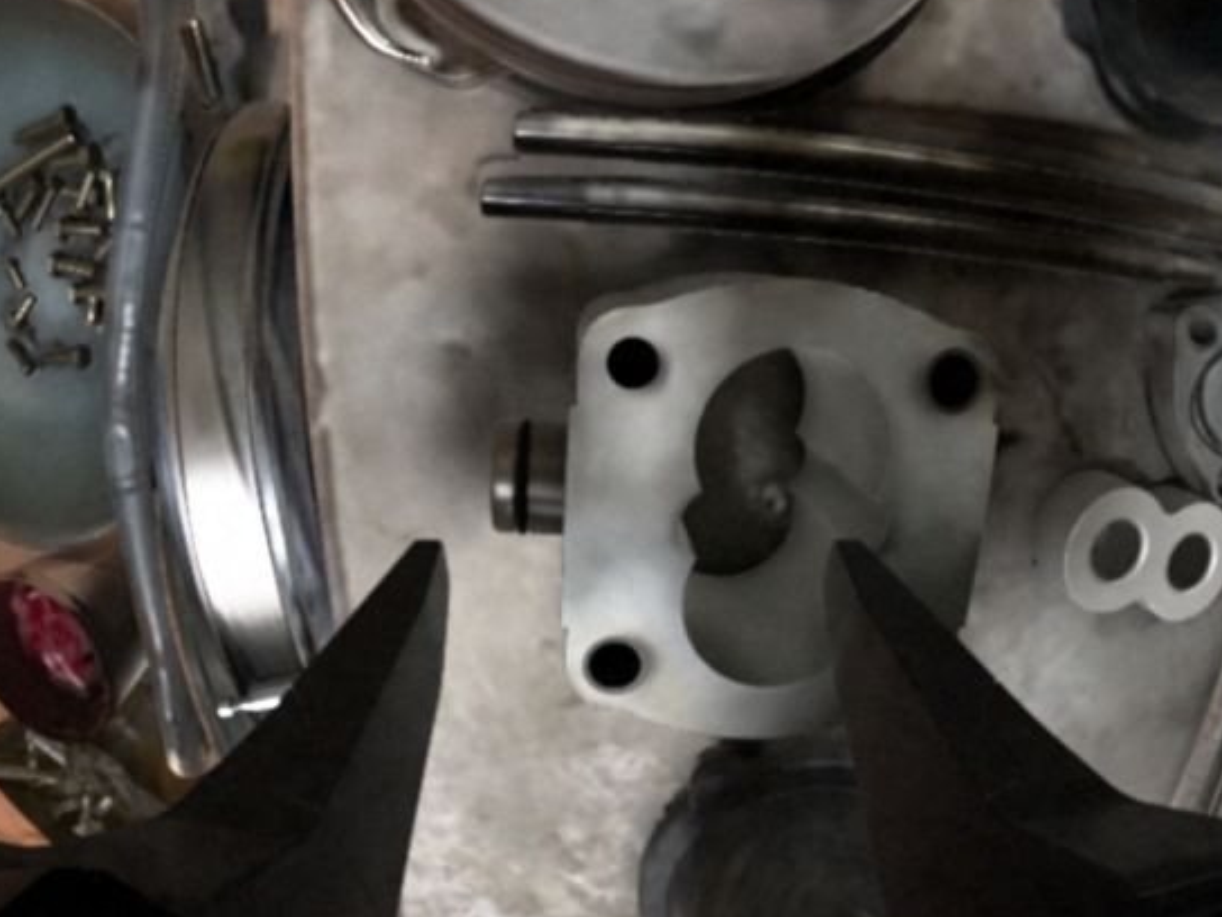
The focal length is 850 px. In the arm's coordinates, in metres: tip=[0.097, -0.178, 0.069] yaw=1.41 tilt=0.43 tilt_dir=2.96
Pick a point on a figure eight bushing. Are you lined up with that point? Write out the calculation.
Figure eight bushing: at (1151, 558)
Where the gripper would land: (626, 482)
Offset right in the picture ≈ 0.170 m
Offset up in the picture ≈ -0.040 m
Picture right, in the arm's axes = (cos(yaw), sin(yaw)) = (cos(1.41), sin(1.41)) = (0.160, 0.987)
Picture up, in the arm's axes = (-sin(yaw), cos(yaw)) = (-0.987, 0.160)
Move = offset right · picture right + offset up · picture up = 0.170 · (0.160, 0.987) + (-0.040) · (-0.987, 0.160) = (0.067, 0.161) m
Goal = tip + move = (0.097, -0.178) + (0.067, 0.161) = (0.164, -0.017) m
Length of the move = √(0.067² + 0.161²) = 0.174 m
Lined up (within 0.02 m)? 0.174 ≥ 0.02, so no
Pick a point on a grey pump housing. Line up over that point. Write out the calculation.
Grey pump housing: at (861, 423)
Where the gripper would land: (626, 482)
Offset right in the picture ≈ 0.055 m
Offset up in the picture ≈ 0.008 m
Picture right, in the arm's axes = (cos(yaw), sin(yaw)) = (cos(1.41), sin(1.41)) = (0.160, 0.987)
Picture up, in the arm's axes = (-sin(yaw), cos(yaw)) = (-0.987, 0.160)
Move = offset right · picture right + offset up · picture up = 0.055 · (0.160, 0.987) + 0.008 · (-0.987, 0.160) = (0.001, 0.056) m
Goal = tip + move = (0.097, -0.178) + (0.001, 0.056) = (0.098, -0.122) m
Length of the move = √(0.001² + 0.056²) = 0.056 m
Lined up to begin with (within 0.02 m)? 0.056 ≥ 0.02, so no
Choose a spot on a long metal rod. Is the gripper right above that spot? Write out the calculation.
Long metal rod: at (1099, 250)
Where the gripper would land: (626, 482)
Offset right in the picture ≈ 0.144 m
Offset up in the picture ≈ 0.053 m
Picture right, in the arm's axes = (cos(yaw), sin(yaw)) = (cos(1.41), sin(1.41)) = (0.160, 0.987)
Picture up, in the arm's axes = (-sin(yaw), cos(yaw)) = (-0.987, 0.160)
Move = offset right · picture right + offset up · picture up = 0.144 · (0.160, 0.987) + 0.053 · (-0.987, 0.160) = (-0.029, 0.151) m
Goal = tip + move = (0.097, -0.178) + (-0.029, 0.151) = (0.068, -0.027) m
Length of the move = √((-0.029)² + 0.151²) = 0.154 m
Lined up (within 0.02 m)? 0.154 ≥ 0.02, so no
